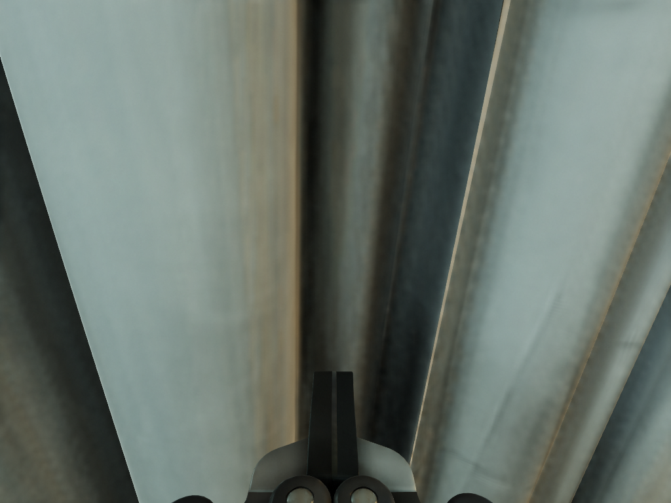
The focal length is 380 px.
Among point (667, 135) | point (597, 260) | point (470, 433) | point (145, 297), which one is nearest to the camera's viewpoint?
point (145, 297)

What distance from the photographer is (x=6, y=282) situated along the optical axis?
183 mm

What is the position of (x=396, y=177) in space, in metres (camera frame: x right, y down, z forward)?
(0.038, -0.047, 0.239)

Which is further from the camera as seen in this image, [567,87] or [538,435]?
[538,435]

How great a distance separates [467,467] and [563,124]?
0.909ft

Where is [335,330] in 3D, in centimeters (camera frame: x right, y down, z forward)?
(0.0, 5.6, 27.2)

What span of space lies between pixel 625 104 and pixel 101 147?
9.35 inches

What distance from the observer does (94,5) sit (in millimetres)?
109

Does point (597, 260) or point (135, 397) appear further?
point (597, 260)

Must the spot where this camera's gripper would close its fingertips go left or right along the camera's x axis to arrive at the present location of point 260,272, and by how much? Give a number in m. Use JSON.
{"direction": "left", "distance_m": 0.029}

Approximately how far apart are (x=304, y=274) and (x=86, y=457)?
0.583 feet

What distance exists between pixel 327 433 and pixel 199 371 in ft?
0.305

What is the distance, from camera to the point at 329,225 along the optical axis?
0.799 ft

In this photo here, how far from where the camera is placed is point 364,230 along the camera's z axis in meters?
0.231

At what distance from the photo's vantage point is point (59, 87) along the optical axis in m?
0.120

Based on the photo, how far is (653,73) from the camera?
0.185m

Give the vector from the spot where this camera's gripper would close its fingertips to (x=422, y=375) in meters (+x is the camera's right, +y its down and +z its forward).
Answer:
(0.072, 0.056, 0.191)

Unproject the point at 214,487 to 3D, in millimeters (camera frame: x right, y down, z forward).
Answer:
(-62, 121, 195)

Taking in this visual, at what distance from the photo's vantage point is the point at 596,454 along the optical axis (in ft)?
1.706

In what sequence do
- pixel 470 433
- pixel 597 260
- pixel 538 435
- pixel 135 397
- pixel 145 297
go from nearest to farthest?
pixel 145 297
pixel 135 397
pixel 597 260
pixel 538 435
pixel 470 433

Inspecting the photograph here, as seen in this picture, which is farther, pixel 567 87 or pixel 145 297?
pixel 567 87

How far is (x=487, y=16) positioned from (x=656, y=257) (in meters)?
0.202

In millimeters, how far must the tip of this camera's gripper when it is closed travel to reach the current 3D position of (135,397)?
109

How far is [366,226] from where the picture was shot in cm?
23.0

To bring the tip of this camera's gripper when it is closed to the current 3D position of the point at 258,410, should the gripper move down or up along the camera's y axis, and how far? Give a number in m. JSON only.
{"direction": "down", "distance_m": 0.030}

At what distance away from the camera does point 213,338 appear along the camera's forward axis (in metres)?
0.157

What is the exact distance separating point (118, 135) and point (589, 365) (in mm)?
354
